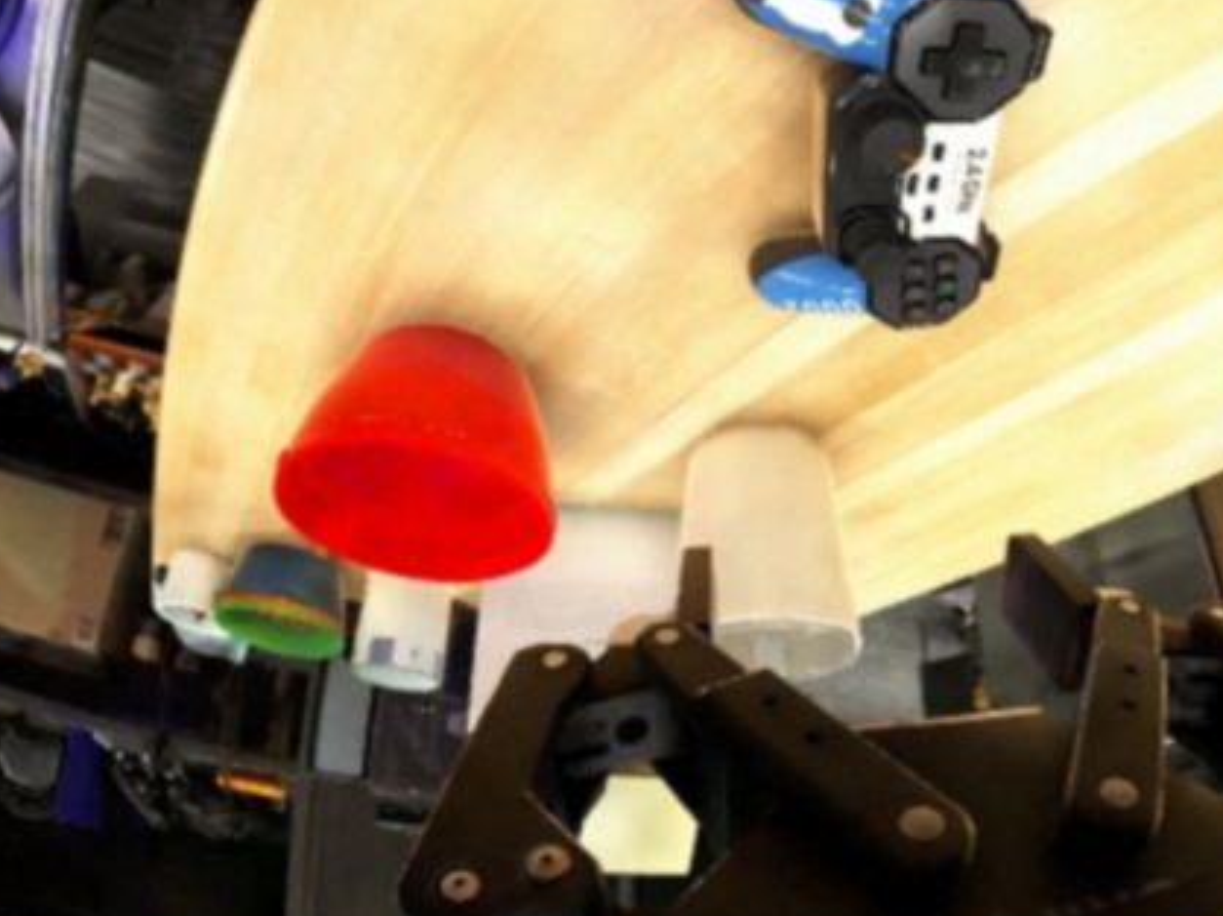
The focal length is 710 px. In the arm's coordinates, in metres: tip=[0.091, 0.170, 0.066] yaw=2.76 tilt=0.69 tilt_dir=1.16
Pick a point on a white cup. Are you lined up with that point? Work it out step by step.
White cup: pixel (765, 575)
Spot straight below the gripper: (801, 175)
Error right in the image ≈ -0.016 m
Error up in the image ≈ -0.145 m
Image right, in the arm's axes = (cos(yaw), sin(yaw)) = (cos(2.76), sin(2.76)) = (-0.928, 0.372)
Image up, in the arm's axes = (-sin(yaw), cos(yaw)) = (-0.372, -0.928)
Move = error right * image right + error up * image up = -0.016 * (-0.928, 0.372) + (-0.145) * (-0.372, -0.928) = (0.069, 0.129) m
Goal = tip + move = (0.091, 0.170) + (0.069, 0.129) = (0.160, 0.299) m
Length of the move = sqrt(0.069^2 + 0.129^2) = 0.146 m
Lined up (within 0.02 m)? 0.146 >= 0.02, so no
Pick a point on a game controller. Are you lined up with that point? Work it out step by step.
Game controller: pixel (882, 223)
Spot straight below the gripper: (801, 175)
Error right in the image ≈ 0.022 m
Error up in the image ≈ 0.010 m (as if seen from straight overhead; perspective puts the point's pixel below the landing spot)
Image right, in the arm's axes = (cos(yaw), sin(yaw)) = (cos(2.76), sin(2.76)) = (-0.928, 0.372)
Image up, in the arm's axes = (-sin(yaw), cos(yaw)) = (-0.372, -0.928)
Move = error right * image right + error up * image up = 0.022 * (-0.928, 0.372) + 0.010 * (-0.372, -0.928) = (-0.024, -0.001) m
Goal = tip + move = (0.091, 0.170) + (-0.024, -0.001) = (0.067, 0.169) m
Length of the move = sqrt((-0.024)^2 + (-0.001)^2) = 0.024 m
Lined up (within 0.02 m)? 0.024 >= 0.02, so no
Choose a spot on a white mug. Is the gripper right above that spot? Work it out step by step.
White mug: pixel (399, 642)
Spot straight below the gripper: (801, 175)
Error right in the image ≈ -0.276 m
Error up in the image ≈ -0.301 m
Image right, in the arm's axes = (cos(yaw), sin(yaw)) = (cos(2.76), sin(2.76)) = (-0.928, 0.372)
Image up, in the arm's axes = (-sin(yaw), cos(yaw)) = (-0.372, -0.928)
Move = error right * image right + error up * image up = -0.276 * (-0.928, 0.372) + (-0.301) * (-0.372, -0.928) = (0.368, 0.177) m
Goal = tip + move = (0.091, 0.170) + (0.368, 0.177) = (0.459, 0.347) m
Length of the move = sqrt(0.368^2 + 0.177^2) = 0.408 m
Lined up (within 0.02 m)? 0.408 >= 0.02, so no
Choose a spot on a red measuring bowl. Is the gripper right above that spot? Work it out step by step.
Red measuring bowl: pixel (375, 481)
Spot straight below the gripper: (801, 175)
Error right in the image ≈ -0.229 m
Error up in the image ≈ -0.150 m
Image right, in the arm's axes = (cos(yaw), sin(yaw)) = (cos(2.76), sin(2.76)) = (-0.928, 0.372)
Image up, in the arm's axes = (-sin(yaw), cos(yaw)) = (-0.372, -0.928)
Move = error right * image right + error up * image up = -0.229 * (-0.928, 0.372) + (-0.150) * (-0.372, -0.928) = (0.268, 0.054) m
Goal = tip + move = (0.091, 0.170) + (0.268, 0.054) = (0.359, 0.224) m
Length of the move = sqrt(0.268^2 + 0.054^2) = 0.273 m
Lined up (within 0.02 m)? 0.273 >= 0.02, so no
